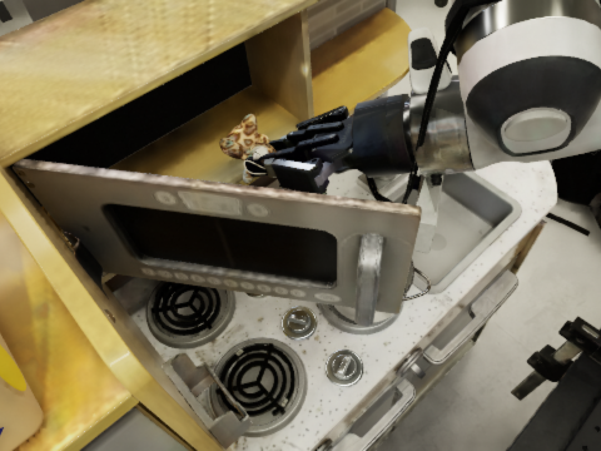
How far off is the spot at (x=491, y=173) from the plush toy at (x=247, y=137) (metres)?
0.541m.

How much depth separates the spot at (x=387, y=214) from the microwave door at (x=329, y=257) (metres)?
0.077m.

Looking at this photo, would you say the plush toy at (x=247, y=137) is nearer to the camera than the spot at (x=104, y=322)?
Nope.

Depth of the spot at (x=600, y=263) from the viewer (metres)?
1.382m.

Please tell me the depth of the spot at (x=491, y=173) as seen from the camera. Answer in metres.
0.874m.

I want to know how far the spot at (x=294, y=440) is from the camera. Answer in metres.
0.637m.

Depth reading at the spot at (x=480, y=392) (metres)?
1.198m.

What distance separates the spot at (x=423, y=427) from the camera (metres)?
1.162m.

